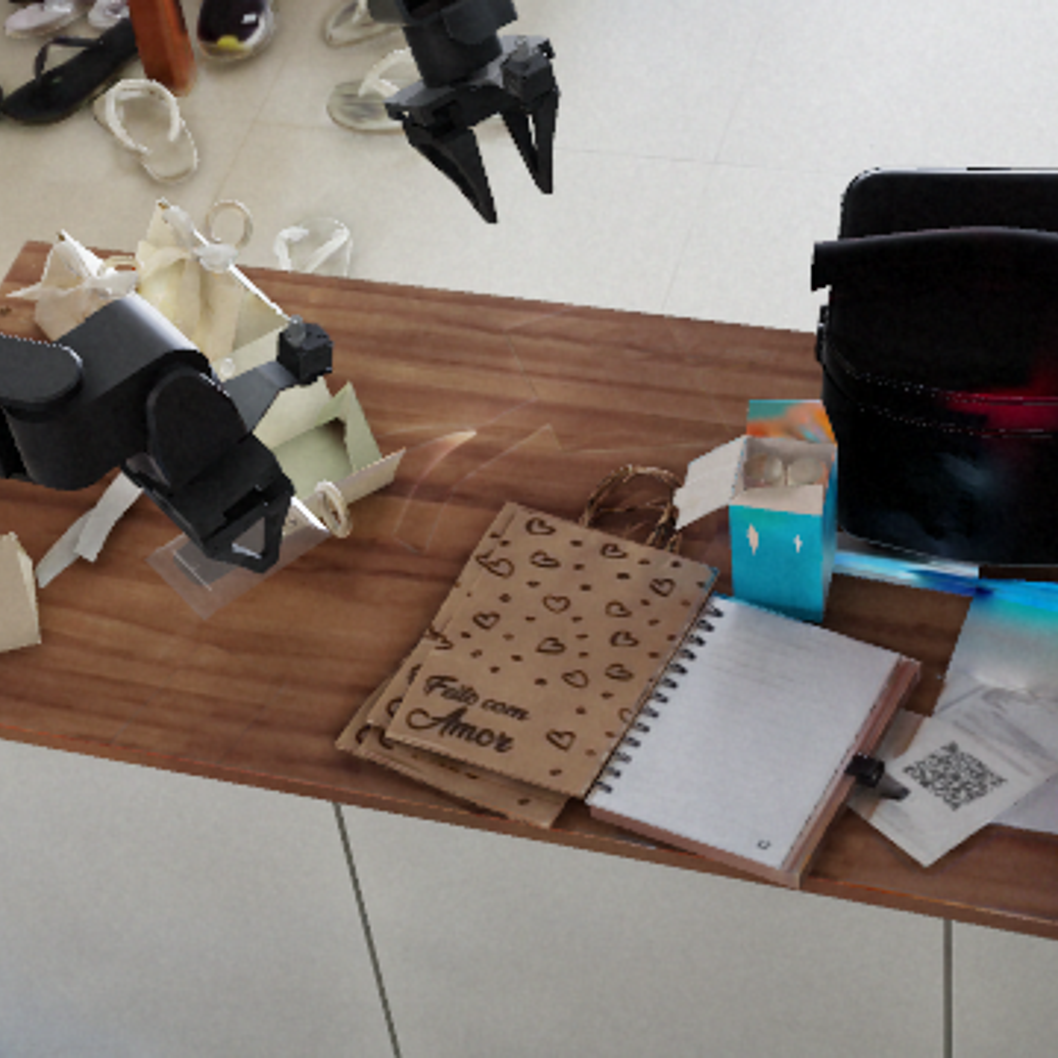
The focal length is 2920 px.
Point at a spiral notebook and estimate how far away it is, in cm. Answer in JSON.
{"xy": [736, 709], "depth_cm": 177.8}
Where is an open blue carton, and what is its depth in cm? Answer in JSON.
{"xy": [786, 583], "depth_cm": 181.0}
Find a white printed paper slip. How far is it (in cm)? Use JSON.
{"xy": [938, 797], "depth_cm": 171.9}
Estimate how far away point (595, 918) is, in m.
1.827
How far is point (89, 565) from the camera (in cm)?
198.8
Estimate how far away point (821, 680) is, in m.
1.781
